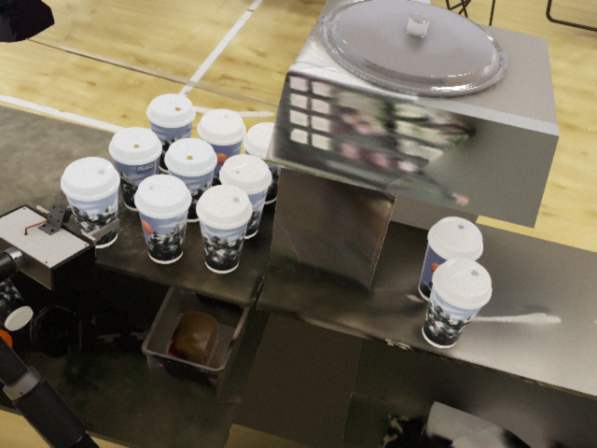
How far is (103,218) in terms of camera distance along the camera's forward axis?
1028 millimetres

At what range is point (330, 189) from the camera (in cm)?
96.7

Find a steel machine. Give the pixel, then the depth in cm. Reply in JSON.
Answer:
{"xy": [333, 123], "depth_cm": 81.5}

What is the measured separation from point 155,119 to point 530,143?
2.245ft

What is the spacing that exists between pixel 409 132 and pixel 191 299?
2.448ft

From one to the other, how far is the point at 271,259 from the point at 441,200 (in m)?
0.392

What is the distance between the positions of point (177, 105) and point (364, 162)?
51.0 centimetres

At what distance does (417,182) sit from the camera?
808 mm

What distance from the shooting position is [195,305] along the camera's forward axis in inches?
54.83

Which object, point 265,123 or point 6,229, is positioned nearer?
point 6,229

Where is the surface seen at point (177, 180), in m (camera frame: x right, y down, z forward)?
(-0.201, -0.072, 1.033)

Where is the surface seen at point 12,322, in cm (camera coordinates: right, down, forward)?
(-60.6, 20.9, 132.0)

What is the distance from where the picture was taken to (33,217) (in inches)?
38.92

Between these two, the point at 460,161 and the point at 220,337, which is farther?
the point at 220,337

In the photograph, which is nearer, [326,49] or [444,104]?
[444,104]

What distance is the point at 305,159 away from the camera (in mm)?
822

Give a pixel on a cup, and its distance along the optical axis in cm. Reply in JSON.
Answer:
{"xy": [89, 221], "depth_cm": 102.4}

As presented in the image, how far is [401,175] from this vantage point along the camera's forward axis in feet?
2.657

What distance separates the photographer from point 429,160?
2.641 feet
